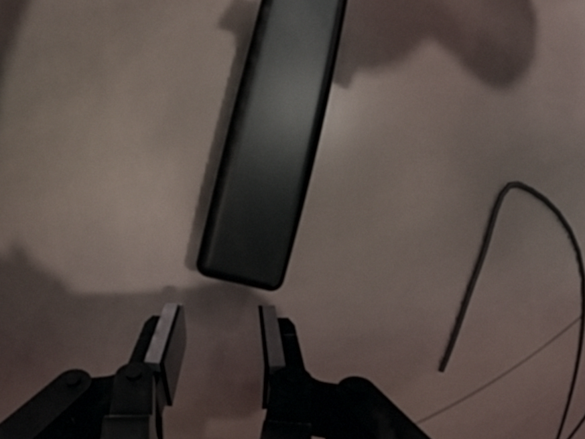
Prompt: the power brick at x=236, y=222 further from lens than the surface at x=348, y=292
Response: No

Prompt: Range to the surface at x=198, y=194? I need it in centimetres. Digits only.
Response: 22.7

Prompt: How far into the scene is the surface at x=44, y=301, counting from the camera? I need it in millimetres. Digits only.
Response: 218

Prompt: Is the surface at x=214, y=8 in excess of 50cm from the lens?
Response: No

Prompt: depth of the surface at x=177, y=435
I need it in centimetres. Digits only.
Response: 24.7

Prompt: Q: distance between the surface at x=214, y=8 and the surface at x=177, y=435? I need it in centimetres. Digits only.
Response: 33.4

